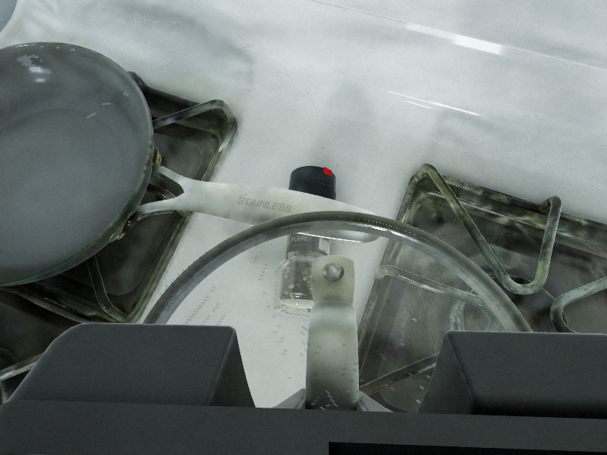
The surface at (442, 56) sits 36.6 cm from the camera.
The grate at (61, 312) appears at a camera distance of 36.8 cm.
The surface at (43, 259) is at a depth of 34.3 cm.
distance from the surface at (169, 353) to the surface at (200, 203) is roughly 25.3 cm
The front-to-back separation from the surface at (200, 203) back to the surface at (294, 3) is 8.9 cm.
